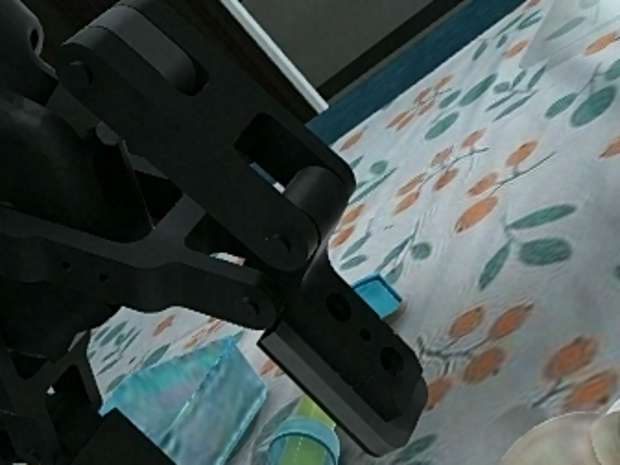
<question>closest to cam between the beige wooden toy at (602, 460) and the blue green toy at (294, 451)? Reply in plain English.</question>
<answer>The nearer to the camera, of the beige wooden toy at (602, 460) and the blue green toy at (294, 451), is the beige wooden toy.</answer>
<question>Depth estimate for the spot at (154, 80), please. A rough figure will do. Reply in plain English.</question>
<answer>Looking through the camera, the spot at (154, 80) is about 8 in away.</answer>
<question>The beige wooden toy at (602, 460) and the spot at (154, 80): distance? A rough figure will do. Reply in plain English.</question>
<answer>The spot at (154, 80) lies at a distance from the beige wooden toy at (602, 460) of about 7 in.</answer>
